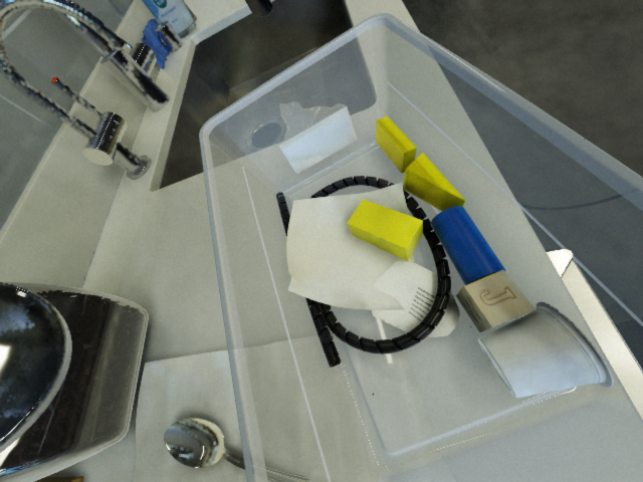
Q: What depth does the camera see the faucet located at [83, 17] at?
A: approximately 0.331 m
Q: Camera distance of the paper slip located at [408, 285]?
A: approximately 0.216 m
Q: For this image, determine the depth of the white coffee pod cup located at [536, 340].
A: approximately 0.144 m
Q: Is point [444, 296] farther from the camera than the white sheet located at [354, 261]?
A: no
